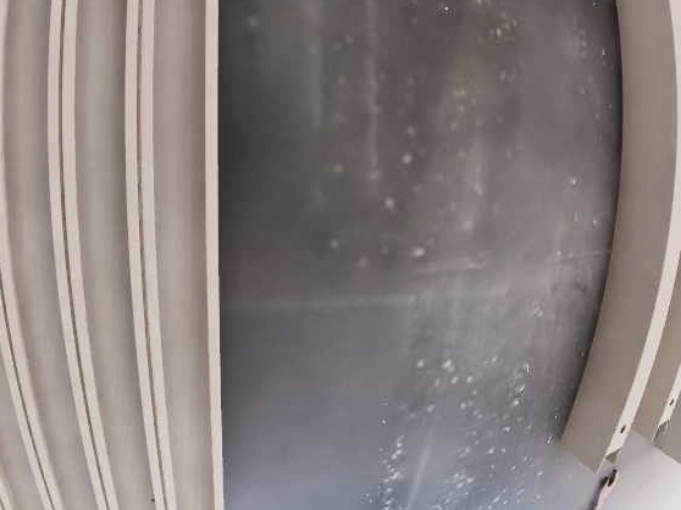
further back: point (103,358) or point (632,413)	Point (632,413).
point (532,476) depth estimate	25.6 cm.
dist point (103,358) to point (637,358)	25.0 cm.
point (396,344) depth (from camera)	18.3 cm.
nearest pick (point (29,1), point (242,96))	Point (29,1).
